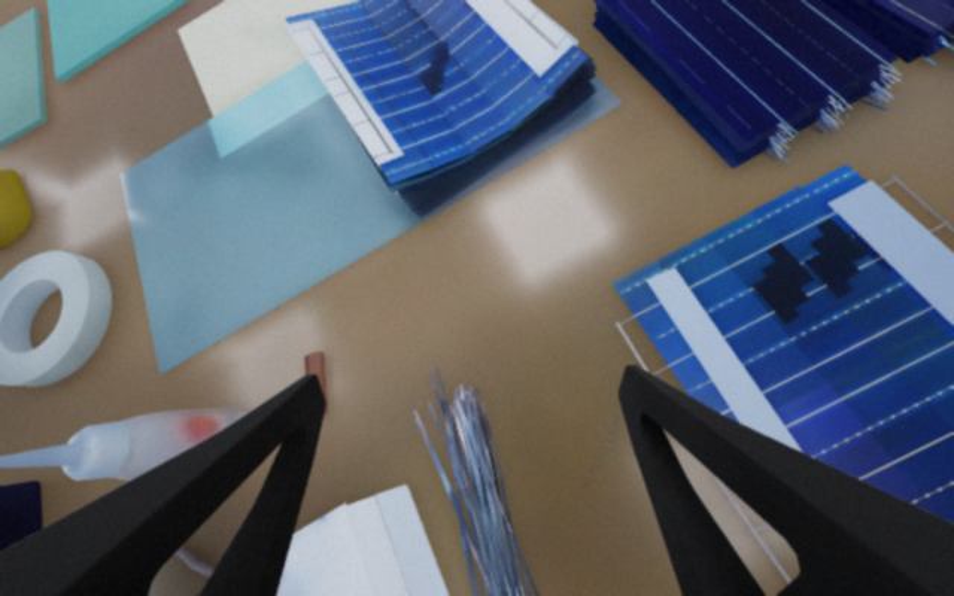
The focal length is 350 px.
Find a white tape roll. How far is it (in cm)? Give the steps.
Location: (66, 338)
Edge pixels: (55, 250), (55, 381)
Size in the image = 381 - 250 = 131 px
Real size ~ 12.1 cm
Depth = focal length * real size / size in the image = 350 * 12.1 / 131 = 32.3 cm
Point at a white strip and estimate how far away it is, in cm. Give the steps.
Location: (893, 222)
Edge pixels: (890, 265), (925, 228)
Size in the image = sqrt((925 - 890)**2 + (265 - 228)**2) = 51 px
Real size ~ 3.2 cm
Depth = focal length * real size / size in the image = 350 * 3.2 / 51 = 22.0 cm
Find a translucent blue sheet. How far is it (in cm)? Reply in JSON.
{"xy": [203, 261], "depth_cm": 31.2}
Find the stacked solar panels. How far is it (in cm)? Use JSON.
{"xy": [428, 97], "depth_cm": 28.8}
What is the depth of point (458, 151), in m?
0.266
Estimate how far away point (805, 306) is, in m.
0.213
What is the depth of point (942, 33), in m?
0.235
